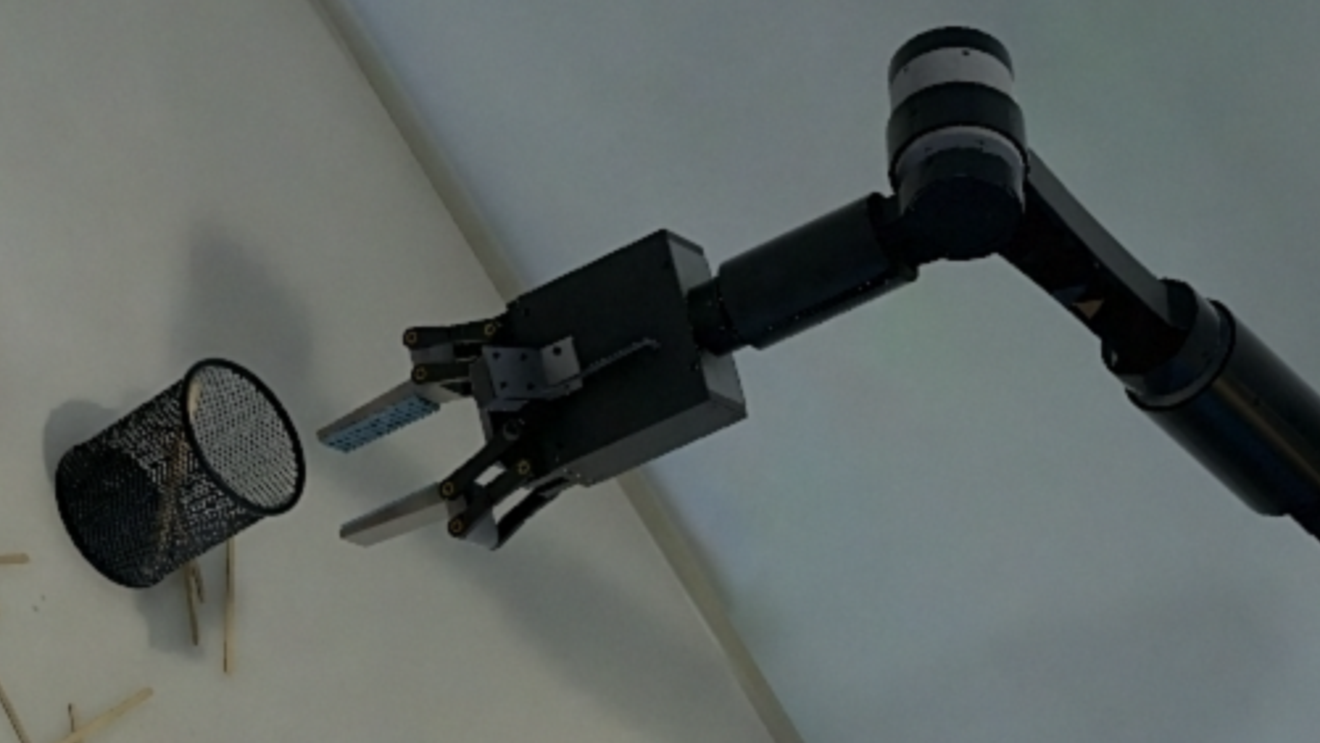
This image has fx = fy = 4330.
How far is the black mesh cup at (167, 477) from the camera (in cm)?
225.2
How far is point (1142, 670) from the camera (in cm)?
256.2
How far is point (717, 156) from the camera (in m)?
2.592
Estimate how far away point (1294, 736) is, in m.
2.529
